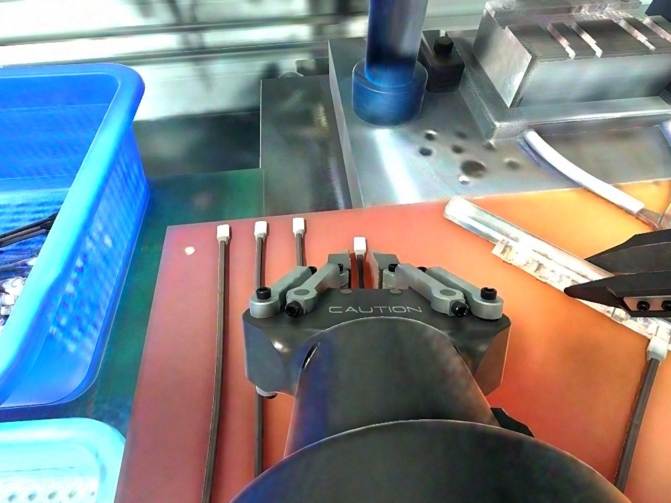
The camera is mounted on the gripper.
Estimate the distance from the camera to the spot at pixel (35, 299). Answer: It's about 0.205 metres away.
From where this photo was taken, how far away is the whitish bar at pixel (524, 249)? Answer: It's roughly 0.226 metres from the lens.
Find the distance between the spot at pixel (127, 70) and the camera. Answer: Somewhere near 0.344 metres.
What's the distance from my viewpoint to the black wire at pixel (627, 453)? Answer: Close to 0.164 metres.
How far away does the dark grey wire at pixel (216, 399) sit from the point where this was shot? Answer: Roughly 0.183 metres from the viewpoint.
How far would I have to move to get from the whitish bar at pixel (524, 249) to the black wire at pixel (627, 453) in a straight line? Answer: They're about 0.116 metres apart.
